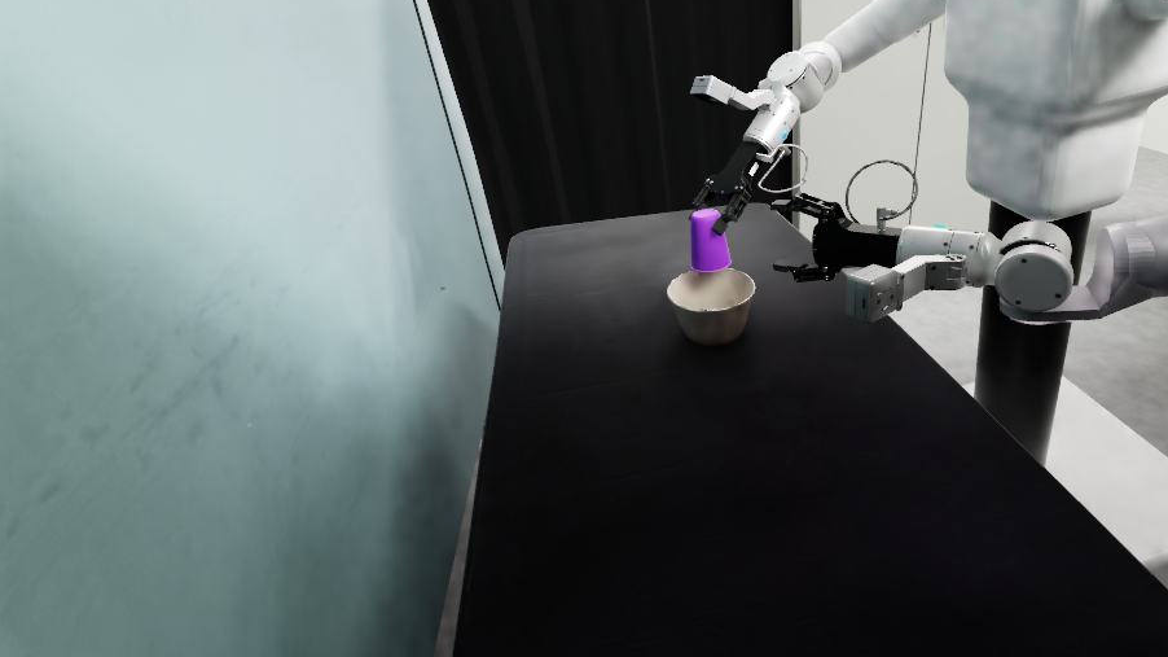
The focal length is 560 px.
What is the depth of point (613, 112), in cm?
214.5
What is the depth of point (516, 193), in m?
2.225
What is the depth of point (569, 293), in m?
1.024
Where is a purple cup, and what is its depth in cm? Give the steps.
Location: (706, 240)
Edges: (710, 208), (710, 272)
Apparent size = 272 - 208 = 64 px
Real size ≈ 9.6 cm
Depth = focal length * real size / apparent size = 560 * 9.6 / 64 = 84.0 cm
